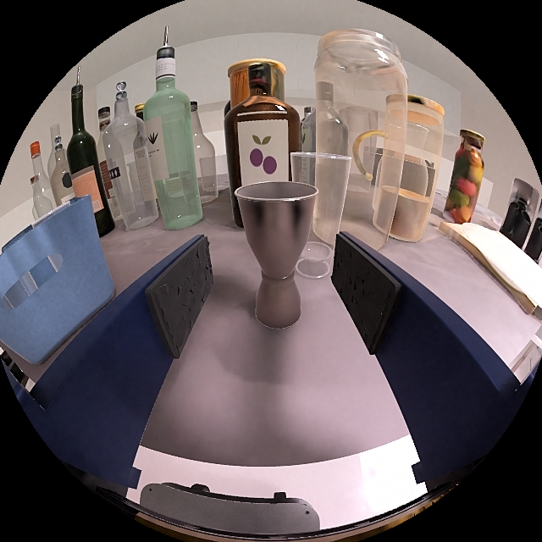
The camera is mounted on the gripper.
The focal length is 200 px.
Q1. Is it the steel jigger at pixel x=279, y=209 or the wooden board at pixel x=461, y=239 that's closer to the camera?
A1. the steel jigger

Q2. Please tell me the depth of the surface at x=354, y=260 as seen from the camera.
A2. 0.066 metres

Q3. Is the green glass bottle at pixel x=167, y=150 or is the blue plastic tray at pixel x=55, y=318 the farther one from the camera?
A3. the green glass bottle

Q4. does the camera sit more than 0.03 metres from the surface at x=356, y=294
True or false?
A4. true

Q5. What is the depth value of the clear liquor bottle at pixel x=138, y=177?
A5. 0.259 metres

Q6. What distance is there between the green glass bottle at pixel x=167, y=150 and the blue plastic tray at pixel x=55, y=318?
A6. 0.241 metres

